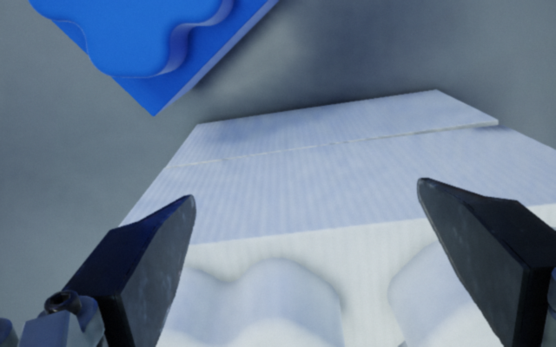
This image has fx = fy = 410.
- Does the end effector have to travel left to line up with the stacking block at (378, 119)?
- no
- In which lateral direction, left or right, does pixel (412, 93) sit relative to the gripper?
- Right, no doubt.
- Looking down the gripper's axis, how far ahead of the tips is the stacking block at (378, 119)? Round it.
- Around 28 centimeters to go.
